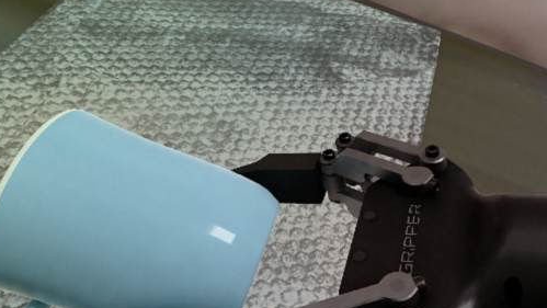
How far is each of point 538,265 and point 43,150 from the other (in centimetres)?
17.0

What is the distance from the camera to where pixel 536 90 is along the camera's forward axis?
471 mm

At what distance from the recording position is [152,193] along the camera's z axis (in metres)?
0.191

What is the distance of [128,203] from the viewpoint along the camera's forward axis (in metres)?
0.188

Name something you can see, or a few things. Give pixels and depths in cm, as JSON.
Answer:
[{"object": "light blue mug", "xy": [161, 243], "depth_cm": 18.4}]

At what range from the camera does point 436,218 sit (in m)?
0.179

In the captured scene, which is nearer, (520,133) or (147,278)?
(147,278)

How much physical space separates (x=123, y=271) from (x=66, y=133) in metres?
0.058

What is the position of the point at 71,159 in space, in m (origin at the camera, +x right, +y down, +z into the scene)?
(-0.075, 0.002, 0.192)

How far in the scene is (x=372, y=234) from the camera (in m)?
0.181

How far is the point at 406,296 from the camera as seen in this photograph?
0.149 metres

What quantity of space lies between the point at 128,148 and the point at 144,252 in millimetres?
44

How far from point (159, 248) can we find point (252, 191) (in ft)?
0.145

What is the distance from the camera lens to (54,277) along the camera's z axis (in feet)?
0.620

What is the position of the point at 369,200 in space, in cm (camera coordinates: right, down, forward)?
(3.7, 1.8, 19.5)

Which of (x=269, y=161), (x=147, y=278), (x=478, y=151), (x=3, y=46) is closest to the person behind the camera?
(x=147, y=278)

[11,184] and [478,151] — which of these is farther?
[478,151]

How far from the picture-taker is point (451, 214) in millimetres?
179
